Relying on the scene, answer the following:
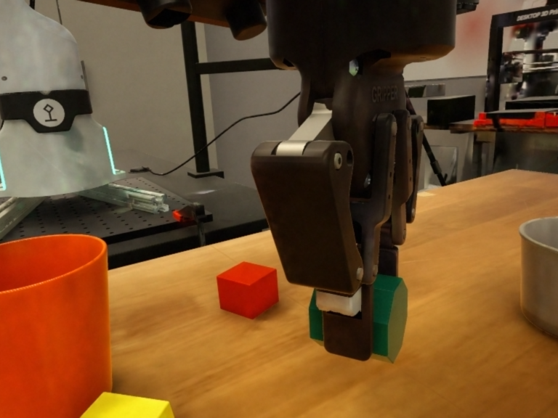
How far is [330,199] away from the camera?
4.97 inches

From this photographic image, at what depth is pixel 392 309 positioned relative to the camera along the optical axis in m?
0.18

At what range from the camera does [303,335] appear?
27.8 centimetres

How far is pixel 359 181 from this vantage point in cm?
16.1

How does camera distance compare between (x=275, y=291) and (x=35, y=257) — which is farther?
(x=275, y=291)

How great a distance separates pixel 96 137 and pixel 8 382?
1.693ft

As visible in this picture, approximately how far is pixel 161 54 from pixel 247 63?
45.38 inches

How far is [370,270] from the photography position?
165mm

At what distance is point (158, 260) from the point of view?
427 mm

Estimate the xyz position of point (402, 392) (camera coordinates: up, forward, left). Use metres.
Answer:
(-0.097, 0.220, -0.065)

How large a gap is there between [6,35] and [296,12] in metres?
0.56

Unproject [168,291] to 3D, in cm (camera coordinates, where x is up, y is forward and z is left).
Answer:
(-6.9, 35.6, 9.2)

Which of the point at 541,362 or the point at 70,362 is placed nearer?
the point at 70,362

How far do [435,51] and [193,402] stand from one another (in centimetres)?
20.3

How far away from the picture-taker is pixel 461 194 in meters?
0.61

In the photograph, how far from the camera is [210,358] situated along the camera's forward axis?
0.26 metres

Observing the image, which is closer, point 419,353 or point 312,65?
point 312,65
